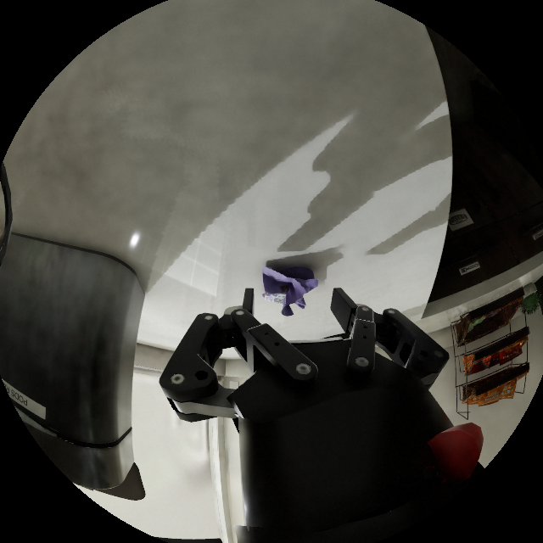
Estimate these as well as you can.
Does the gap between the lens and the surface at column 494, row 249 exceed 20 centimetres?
yep
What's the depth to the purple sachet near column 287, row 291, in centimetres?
about 17.0 centimetres
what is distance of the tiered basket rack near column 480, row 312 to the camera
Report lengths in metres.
about 0.411 metres
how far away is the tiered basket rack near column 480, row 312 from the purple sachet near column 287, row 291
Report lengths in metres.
about 0.765 metres
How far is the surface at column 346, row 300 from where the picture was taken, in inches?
about 5.5 inches
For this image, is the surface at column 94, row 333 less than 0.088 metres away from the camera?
nope
